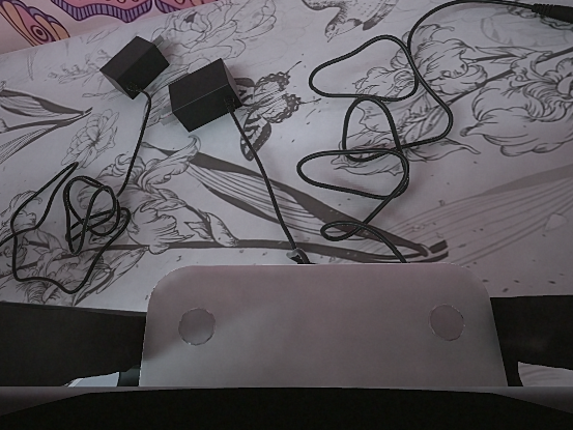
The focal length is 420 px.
distance from the spot at (238, 221) to the spot at (572, 376) in meters? Answer in JSON. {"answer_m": 0.187}
Okay, the spot at (562, 96) versus the spot at (291, 376): which one's closer to the camera? Answer in JSON. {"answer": "spot at (291, 376)"}
From the camera, how far is the spot at (126, 62) in meters? Answer in JSON. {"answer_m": 0.368}
